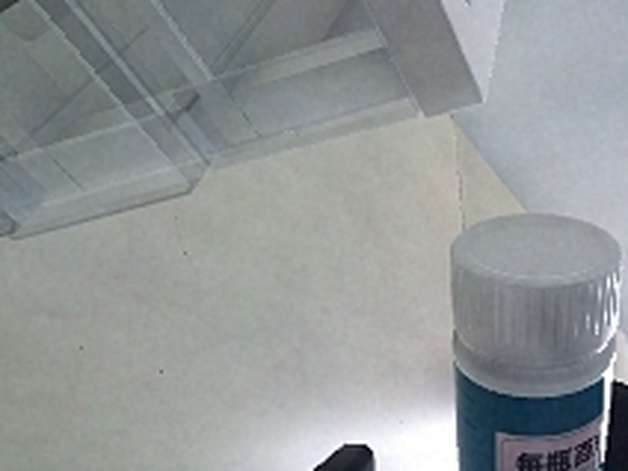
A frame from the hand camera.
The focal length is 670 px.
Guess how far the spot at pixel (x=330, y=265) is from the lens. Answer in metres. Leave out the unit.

0.556

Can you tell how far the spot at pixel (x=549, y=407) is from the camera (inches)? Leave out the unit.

4.9

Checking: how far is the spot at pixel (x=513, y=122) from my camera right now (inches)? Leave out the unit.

34.9

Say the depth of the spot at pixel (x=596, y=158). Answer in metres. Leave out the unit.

0.952

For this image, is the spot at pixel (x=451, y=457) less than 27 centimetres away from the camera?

no

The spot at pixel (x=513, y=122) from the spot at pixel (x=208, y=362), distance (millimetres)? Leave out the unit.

608

